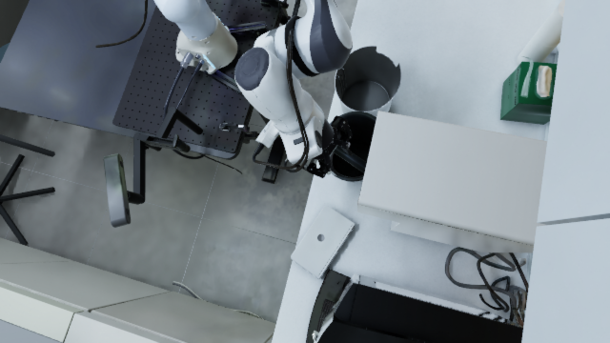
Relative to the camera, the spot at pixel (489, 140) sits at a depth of 58.2 cm.
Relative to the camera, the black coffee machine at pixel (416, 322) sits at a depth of 59.6 cm.
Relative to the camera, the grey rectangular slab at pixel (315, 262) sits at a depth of 92.7 cm.
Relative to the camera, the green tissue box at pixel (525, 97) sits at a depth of 85.2 cm.
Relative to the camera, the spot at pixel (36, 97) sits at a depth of 134.0 cm.
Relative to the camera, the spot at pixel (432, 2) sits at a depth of 107.6 cm.
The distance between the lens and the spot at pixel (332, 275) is 90.4 cm.
